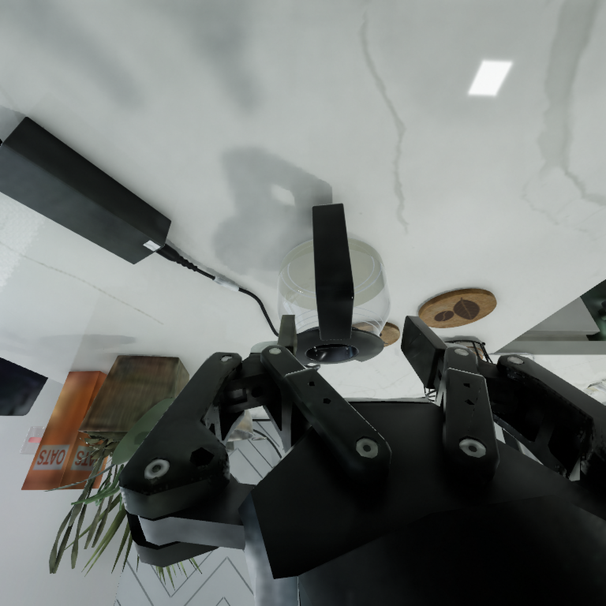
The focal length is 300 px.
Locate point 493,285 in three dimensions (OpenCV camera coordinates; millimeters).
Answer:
(237, -22, 371)

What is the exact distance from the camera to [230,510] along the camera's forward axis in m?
0.069

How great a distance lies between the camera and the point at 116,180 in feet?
0.778

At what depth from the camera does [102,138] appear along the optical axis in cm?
20.8

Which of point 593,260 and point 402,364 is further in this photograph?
point 402,364

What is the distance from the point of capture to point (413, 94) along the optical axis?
18.7 centimetres

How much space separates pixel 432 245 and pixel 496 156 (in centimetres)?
9.8

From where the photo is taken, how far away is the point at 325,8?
0.500 feet

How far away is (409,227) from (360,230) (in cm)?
4.6

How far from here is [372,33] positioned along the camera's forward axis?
0.529 feet

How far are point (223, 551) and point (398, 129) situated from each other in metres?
1.155

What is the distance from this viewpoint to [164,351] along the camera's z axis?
0.544 m

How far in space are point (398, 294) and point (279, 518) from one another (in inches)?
13.99

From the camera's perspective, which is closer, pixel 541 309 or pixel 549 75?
pixel 549 75

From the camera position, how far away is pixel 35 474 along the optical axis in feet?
1.743

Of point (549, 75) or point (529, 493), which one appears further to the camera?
point (549, 75)

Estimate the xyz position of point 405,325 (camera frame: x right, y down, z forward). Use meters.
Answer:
(0.056, 0.012, 0.163)
